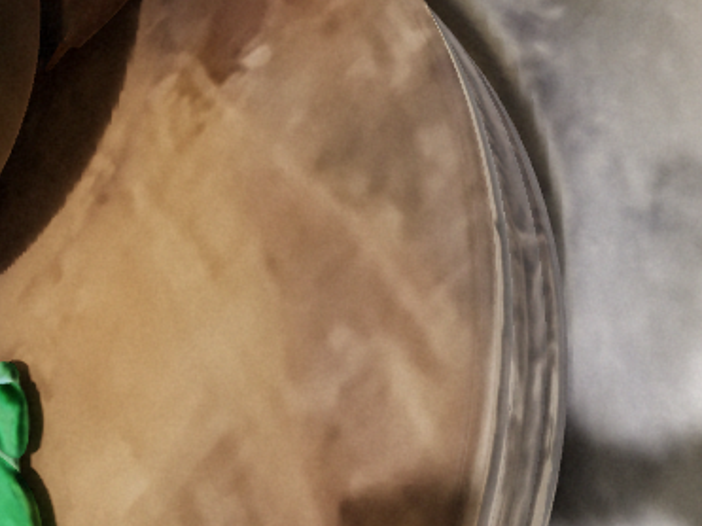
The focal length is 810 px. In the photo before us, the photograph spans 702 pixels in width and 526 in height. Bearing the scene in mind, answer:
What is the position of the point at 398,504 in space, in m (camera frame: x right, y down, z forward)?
(0.011, 0.059, 0.208)

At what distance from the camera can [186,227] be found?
0.846 feet

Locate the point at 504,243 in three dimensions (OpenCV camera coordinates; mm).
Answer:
(41, -6, 223)

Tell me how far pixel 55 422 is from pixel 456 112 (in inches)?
6.42

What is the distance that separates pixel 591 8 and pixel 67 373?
230 mm

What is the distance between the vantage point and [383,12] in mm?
241

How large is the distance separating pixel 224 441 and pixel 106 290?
0.230 feet

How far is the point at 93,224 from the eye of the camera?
277 mm

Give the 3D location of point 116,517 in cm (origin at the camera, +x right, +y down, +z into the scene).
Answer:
(-7.1, 7.6, 24.5)

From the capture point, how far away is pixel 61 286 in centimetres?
27.7

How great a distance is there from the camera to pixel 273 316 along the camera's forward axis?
236 mm

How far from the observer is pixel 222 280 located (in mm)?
247

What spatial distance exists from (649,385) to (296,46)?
15.6cm

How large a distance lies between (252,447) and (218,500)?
0.018m

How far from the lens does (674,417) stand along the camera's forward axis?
0.871 feet

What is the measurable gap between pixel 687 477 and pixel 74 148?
23.2 centimetres

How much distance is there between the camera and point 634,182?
285mm

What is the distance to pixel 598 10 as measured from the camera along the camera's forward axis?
0.304 meters
